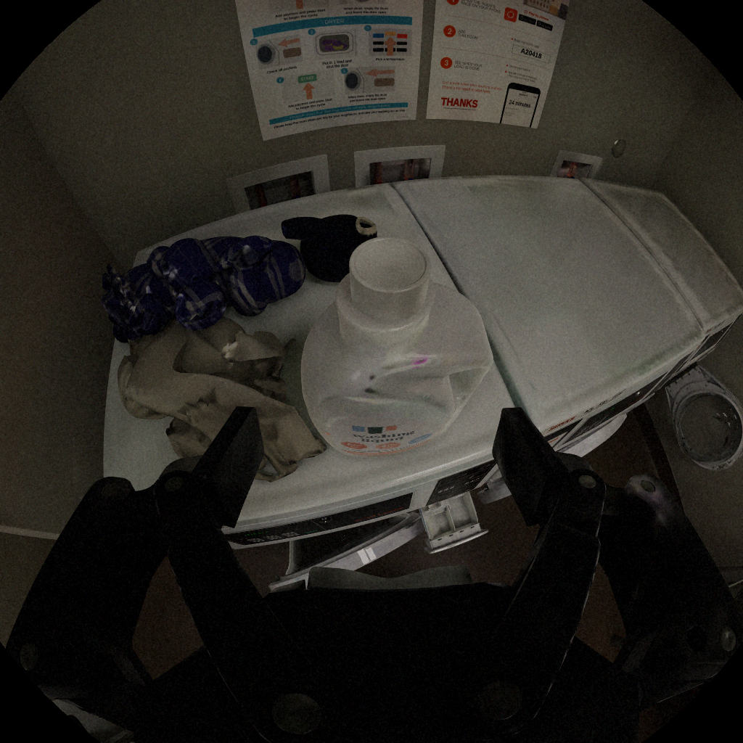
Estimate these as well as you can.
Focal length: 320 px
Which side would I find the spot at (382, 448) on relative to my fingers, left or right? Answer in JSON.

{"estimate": "right"}

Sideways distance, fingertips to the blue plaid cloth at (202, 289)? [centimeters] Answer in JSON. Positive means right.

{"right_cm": -23}

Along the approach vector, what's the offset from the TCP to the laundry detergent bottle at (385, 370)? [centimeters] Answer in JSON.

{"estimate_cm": 9}

